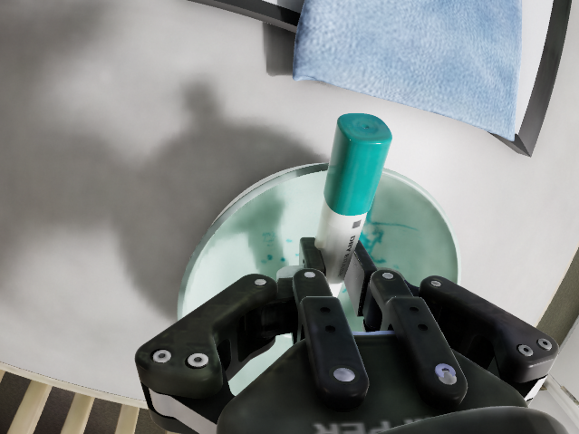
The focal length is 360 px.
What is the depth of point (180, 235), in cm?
22.5
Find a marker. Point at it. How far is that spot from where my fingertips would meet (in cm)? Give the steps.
Where the fingertips would meet: pixel (328, 254), depth: about 17.3 cm
Marker: pixel (337, 232), depth: about 13.7 cm
Ahead = object depth - fingertip depth = 13.7 - 17.3 = -3.6 cm
Right of the fingertips: about -0.5 cm
Down from the fingertips: about -0.8 cm
Distance = sqrt(ahead^2 + right^2 + down^2) = sqrt((-3.6)^2 + (-0.5)^2 + (-0.8)^2) = 3.7 cm
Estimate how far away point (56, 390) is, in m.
1.267
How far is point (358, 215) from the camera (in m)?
0.129
